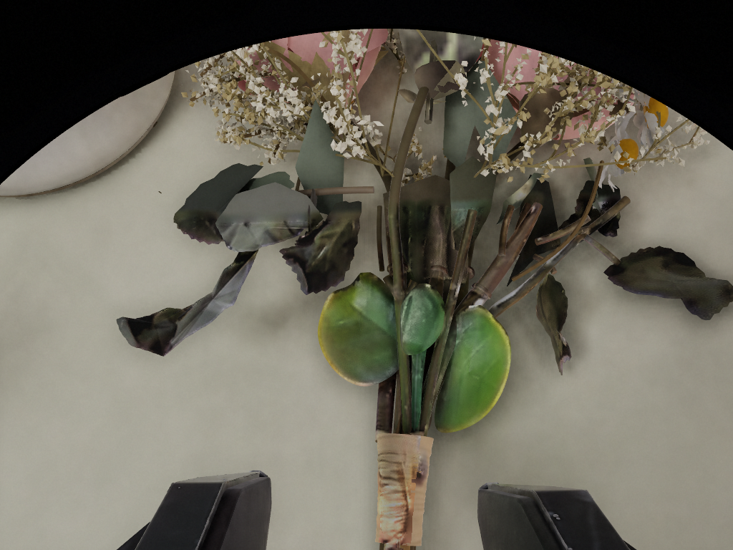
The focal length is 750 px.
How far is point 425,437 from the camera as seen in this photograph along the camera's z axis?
0.150 m

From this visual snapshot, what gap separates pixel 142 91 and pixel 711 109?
201mm

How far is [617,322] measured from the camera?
0.187 m

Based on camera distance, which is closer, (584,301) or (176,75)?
(584,301)

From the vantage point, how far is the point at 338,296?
159 millimetres

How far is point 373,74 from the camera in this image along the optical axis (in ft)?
0.714

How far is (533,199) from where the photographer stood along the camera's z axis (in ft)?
0.625

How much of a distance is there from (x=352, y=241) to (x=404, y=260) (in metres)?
0.023

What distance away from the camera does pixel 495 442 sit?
0.577 ft

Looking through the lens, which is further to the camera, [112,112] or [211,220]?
[112,112]

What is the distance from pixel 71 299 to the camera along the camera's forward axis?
0.633 ft

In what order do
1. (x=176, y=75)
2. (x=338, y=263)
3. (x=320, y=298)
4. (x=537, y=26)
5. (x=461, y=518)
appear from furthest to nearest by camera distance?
(x=176, y=75), (x=320, y=298), (x=461, y=518), (x=338, y=263), (x=537, y=26)

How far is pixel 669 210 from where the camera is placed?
0.650ft

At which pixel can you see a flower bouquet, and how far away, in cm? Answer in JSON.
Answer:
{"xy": [443, 323], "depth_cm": 15.7}

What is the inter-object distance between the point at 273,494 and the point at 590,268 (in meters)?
0.097

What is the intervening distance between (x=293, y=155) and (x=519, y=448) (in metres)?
0.098

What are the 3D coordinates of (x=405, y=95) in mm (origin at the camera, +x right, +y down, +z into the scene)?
(9, -44, 182)

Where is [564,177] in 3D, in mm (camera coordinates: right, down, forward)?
(54, -26, 203)
